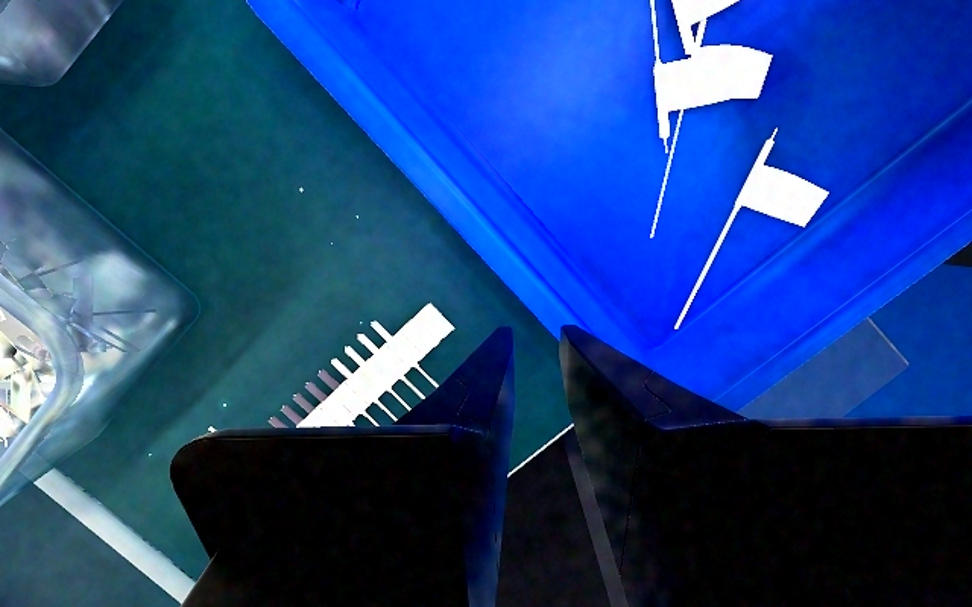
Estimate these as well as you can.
> Along the direction of approach, how far does the white tabbed rod located at (802,201) lie ahead of the tips, in inches? No need to be exact. Tell me briefly.
2 inches or so.
> What's the left-right separation from the fingertips to the white tabbed rod located at (802,201), in inches? No need to be exact. Tell me briefly.
Looks like 4 inches right.
> Is the surface at (731,44) at a distance of less than 10 inches from the tips of the gripper fingers? Reply YES or NO.
YES
> Is the surface at (729,17) left or right of the robot hand? Answer in a sentence.
It's right for the surface at (729,17).
> wrist view, fingers at the surface at (670,81), up or down? Answer in a sentence.
Go up to aim at the surface at (670,81).
